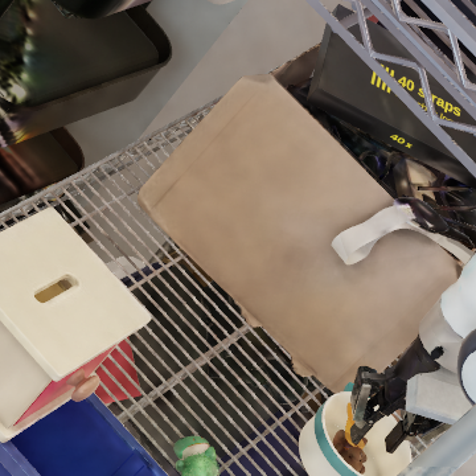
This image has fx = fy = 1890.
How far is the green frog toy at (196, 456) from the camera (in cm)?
208.9
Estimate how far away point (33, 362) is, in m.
1.708
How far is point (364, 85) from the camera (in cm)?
228.5
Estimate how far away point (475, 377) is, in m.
1.890
